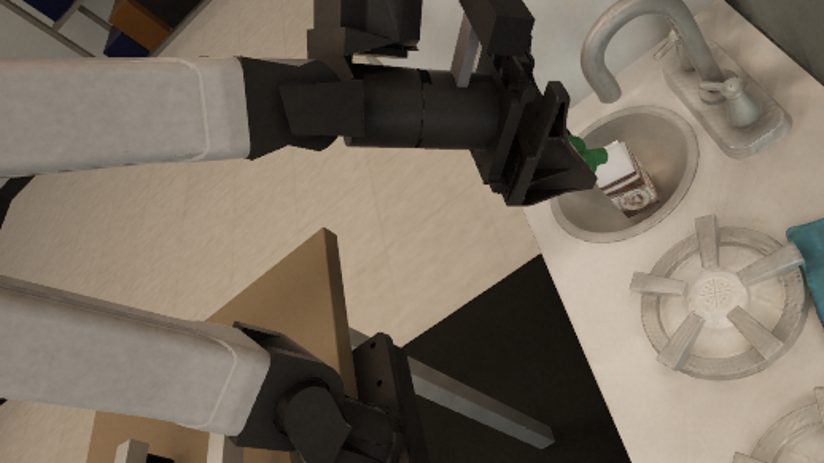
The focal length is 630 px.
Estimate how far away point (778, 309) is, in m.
0.476
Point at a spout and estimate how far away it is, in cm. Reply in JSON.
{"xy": [602, 89], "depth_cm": 54.2}
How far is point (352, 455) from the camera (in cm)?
45.5
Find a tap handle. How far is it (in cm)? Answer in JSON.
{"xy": [745, 118], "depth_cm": 53.9}
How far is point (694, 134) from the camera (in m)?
0.595
